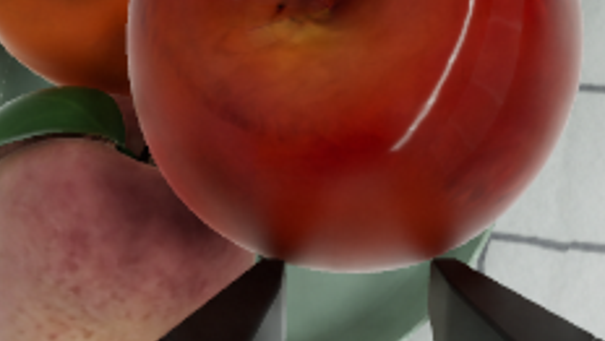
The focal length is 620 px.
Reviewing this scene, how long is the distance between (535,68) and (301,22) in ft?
0.111

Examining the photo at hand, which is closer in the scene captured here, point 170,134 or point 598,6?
point 170,134

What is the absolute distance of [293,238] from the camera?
0.303 ft

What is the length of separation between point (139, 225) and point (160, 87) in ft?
0.154

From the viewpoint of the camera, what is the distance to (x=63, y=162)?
5.19 inches

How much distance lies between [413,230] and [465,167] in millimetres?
12

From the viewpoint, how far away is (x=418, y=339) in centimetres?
18.6

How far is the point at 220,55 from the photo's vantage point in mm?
85

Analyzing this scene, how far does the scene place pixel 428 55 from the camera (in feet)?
0.256

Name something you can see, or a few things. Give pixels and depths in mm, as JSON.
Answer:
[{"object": "red apple", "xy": [277, 61], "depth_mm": 84}]

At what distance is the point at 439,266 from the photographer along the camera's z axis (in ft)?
0.326

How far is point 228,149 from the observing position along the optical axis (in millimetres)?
86

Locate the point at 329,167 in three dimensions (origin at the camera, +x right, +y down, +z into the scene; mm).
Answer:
(4, 0, 82)

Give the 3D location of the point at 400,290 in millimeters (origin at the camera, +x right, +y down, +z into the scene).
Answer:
(29, 35, 183)

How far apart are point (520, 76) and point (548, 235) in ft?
0.377

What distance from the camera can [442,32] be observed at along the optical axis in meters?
0.078
